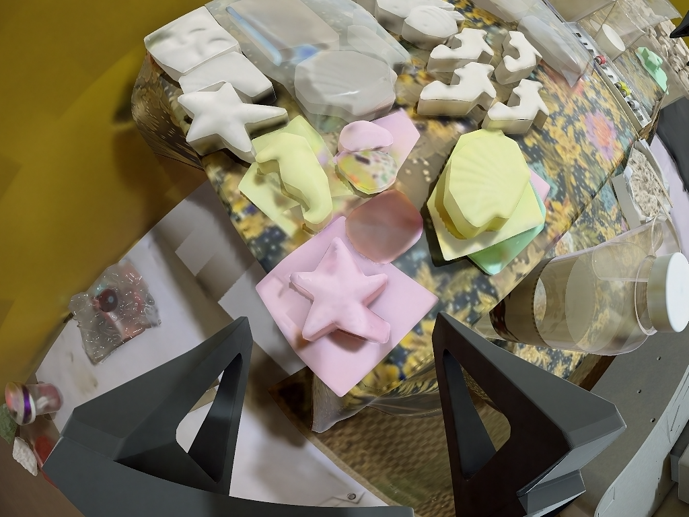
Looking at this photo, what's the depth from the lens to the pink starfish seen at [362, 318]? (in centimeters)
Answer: 15.7
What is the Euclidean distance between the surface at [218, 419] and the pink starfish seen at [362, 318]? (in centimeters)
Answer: 9.1
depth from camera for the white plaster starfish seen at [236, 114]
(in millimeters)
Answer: 170
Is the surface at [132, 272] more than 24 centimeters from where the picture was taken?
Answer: yes
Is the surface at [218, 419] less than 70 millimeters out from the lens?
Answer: no
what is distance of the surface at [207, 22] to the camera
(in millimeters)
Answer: 184
